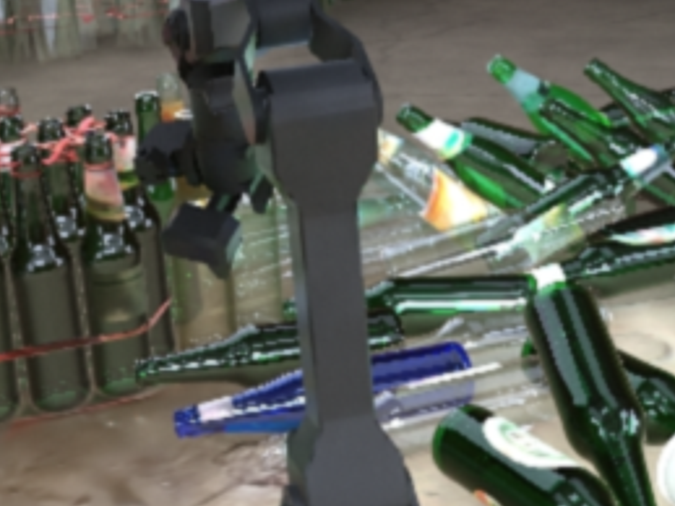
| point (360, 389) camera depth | 32.8 in |
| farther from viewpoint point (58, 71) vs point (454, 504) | point (58, 71) |
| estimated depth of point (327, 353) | 32.3 in |
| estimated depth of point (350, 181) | 31.4 in |
